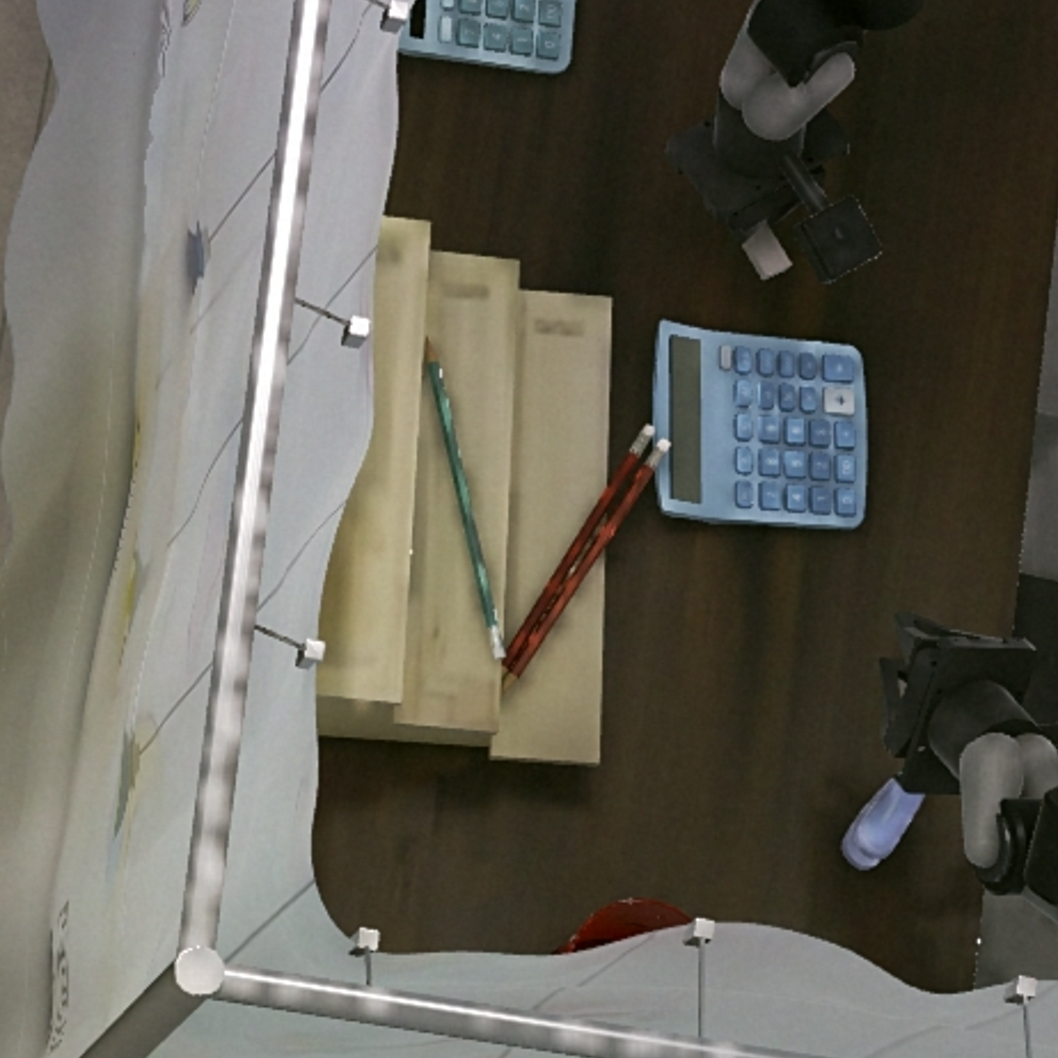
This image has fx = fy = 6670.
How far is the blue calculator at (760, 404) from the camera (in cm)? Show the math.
Real size ≈ 12.6 cm
Endpoints: (755, 524), (763, 337)
Size in the image = √((763 − 755)² + (524 − 337)²) = 187 px
Distance = focal length × real size / size in the image = 6670 × 12.6 / 187 = 449.4 cm
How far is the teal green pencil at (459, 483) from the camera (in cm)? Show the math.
Real size ≈ 21.2 cm
Endpoints: (426, 334), (500, 659)
Size in the image = √((500 − 426)² + (659 − 334)²) = 333 px
Distance = focal length × real size / size in the image = 6670 × 21.2 / 333 = 424.6 cm
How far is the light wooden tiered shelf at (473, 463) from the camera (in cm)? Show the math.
Real size ≈ 31.5 cm
Endpoints: (455, 743), (487, 256)
Size in the image = √((487 − 455)² + (743 − 256)²) = 488 px
Distance = focal length × real size / size in the image = 6670 × 31.5 / 488 = 430.5 cm
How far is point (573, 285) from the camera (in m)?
4.349
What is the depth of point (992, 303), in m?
4.418
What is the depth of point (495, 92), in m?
4.363
